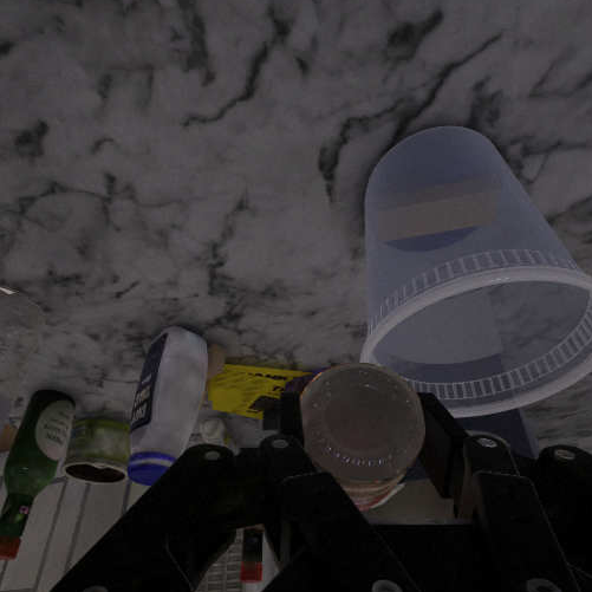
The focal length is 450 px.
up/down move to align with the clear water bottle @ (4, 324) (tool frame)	11 mm down
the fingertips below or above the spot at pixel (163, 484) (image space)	above
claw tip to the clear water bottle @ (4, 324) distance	310 mm
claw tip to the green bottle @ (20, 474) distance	415 mm
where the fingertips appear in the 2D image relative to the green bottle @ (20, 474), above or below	above
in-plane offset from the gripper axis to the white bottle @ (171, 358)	117 mm left, 46 mm down
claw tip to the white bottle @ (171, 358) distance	242 mm
